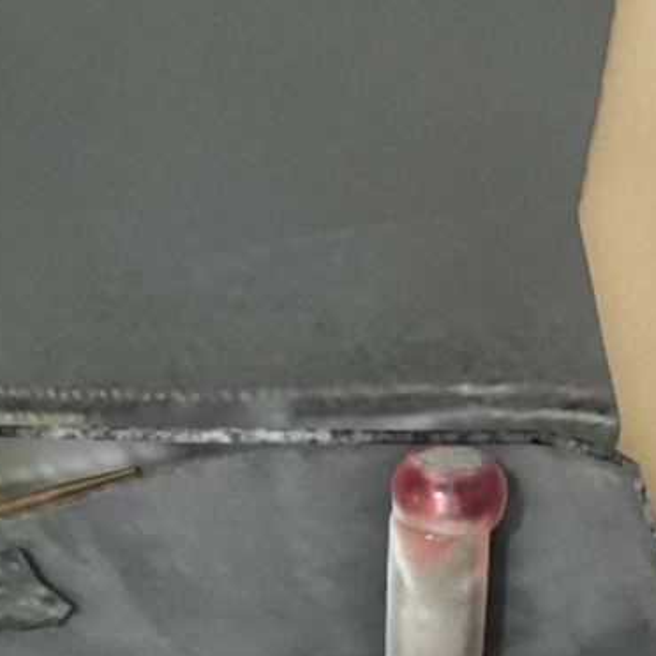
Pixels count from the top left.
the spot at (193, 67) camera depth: 9.2cm
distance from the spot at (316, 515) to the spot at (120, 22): 8.5cm
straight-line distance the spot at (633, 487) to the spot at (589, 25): 7.3cm
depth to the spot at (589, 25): 8.4cm
